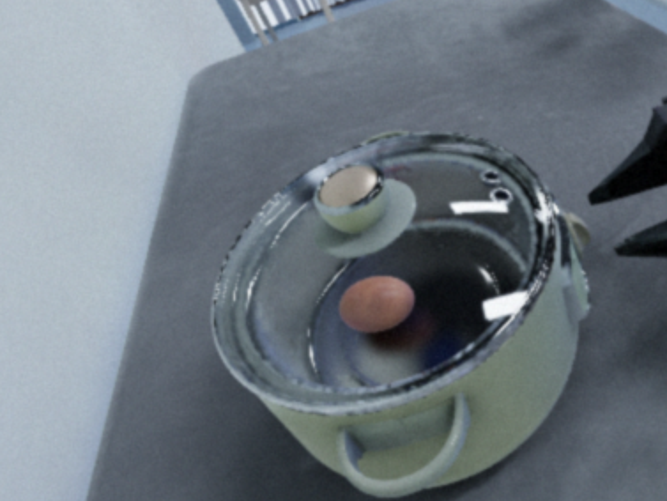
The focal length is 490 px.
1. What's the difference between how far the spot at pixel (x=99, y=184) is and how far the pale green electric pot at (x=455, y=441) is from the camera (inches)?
17.1 inches
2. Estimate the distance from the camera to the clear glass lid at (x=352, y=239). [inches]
12.4 inches
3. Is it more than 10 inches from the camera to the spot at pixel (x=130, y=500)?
Yes
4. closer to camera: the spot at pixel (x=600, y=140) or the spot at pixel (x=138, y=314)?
The spot at pixel (x=600, y=140)
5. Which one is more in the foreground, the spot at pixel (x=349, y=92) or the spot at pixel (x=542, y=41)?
The spot at pixel (x=542, y=41)
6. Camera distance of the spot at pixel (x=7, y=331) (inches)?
19.4 inches
